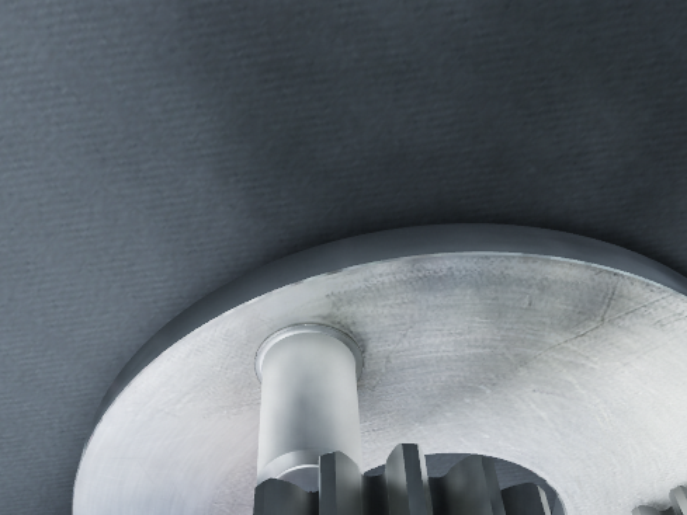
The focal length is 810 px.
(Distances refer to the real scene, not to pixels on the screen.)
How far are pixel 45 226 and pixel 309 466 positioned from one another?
5.3cm

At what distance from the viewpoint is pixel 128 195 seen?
0.387 feet

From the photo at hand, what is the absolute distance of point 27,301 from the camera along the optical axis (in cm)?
12.8

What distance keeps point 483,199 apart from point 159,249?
50 millimetres

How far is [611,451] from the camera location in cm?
14.3

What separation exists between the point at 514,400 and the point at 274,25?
0.072 meters

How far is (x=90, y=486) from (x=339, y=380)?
0.184 feet

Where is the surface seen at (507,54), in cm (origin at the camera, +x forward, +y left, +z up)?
(10.8, -2.2, 2.7)

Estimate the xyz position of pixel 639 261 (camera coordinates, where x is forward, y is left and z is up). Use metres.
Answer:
(0.126, -0.046, -0.001)

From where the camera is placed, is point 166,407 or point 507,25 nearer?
point 507,25

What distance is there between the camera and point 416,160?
4.59 inches

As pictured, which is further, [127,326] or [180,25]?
[127,326]

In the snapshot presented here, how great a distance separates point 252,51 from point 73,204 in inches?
1.41

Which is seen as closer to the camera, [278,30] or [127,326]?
[278,30]

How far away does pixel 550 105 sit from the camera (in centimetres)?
11.3

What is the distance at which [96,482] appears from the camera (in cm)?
14.2

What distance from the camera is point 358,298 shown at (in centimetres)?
12.1

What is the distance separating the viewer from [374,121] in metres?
0.113

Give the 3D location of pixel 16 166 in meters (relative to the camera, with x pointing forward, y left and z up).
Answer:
(0.114, 0.046, 0.013)

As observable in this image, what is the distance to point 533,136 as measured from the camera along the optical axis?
0.378ft
